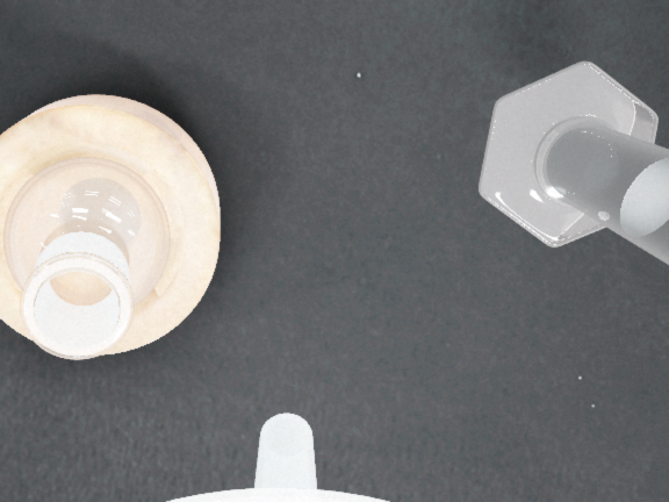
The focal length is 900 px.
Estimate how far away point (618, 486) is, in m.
0.344
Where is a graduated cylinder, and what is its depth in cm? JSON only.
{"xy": [597, 138], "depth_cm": 26.7}
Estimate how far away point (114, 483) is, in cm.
33.1
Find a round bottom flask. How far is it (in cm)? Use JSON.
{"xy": [105, 250], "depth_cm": 22.5}
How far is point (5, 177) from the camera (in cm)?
26.5
